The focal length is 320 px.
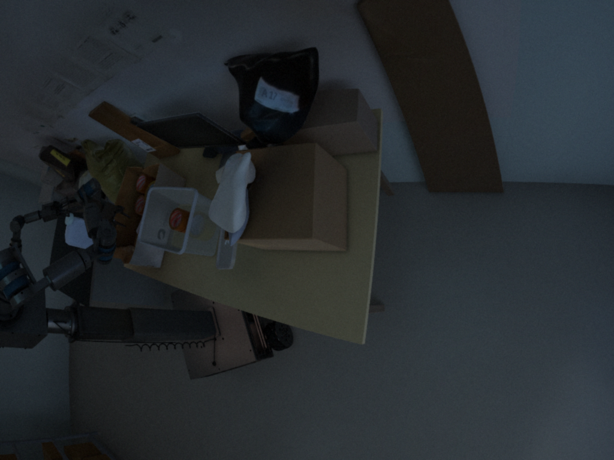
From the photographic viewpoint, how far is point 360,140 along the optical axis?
3.166 ft

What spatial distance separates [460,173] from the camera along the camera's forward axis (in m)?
1.352

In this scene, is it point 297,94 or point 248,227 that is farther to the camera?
point 248,227

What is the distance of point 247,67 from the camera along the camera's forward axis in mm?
800

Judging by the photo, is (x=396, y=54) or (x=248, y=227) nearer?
(x=396, y=54)

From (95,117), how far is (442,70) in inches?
58.02

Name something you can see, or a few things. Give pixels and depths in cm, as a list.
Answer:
- large black mailer bag [286, 81]: 78.3 cm
- black monitor [186, 131]: 117.3 cm
- long flat brown carton [103, 111]: 117.9 cm
- white bag [231, 192]: 83.8 cm
- large brown carton [315, 206]: 84.4 cm
- long brown board [454, 136]: 106.4 cm

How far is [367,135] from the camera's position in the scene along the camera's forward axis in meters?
0.936

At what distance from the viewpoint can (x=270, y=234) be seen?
0.888m

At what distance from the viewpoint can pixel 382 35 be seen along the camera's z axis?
2.242 ft

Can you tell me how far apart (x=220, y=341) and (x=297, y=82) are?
1441mm

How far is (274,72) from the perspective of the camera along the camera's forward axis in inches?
30.43

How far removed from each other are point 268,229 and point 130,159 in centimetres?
125.7

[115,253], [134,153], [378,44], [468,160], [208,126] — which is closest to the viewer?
[378,44]

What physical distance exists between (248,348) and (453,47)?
5.203ft

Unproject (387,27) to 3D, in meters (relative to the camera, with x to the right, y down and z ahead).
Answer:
(0.194, -0.493, 0.650)

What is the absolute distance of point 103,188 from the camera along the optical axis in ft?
5.287

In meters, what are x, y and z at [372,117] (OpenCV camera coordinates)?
(0.217, -0.374, 0.995)
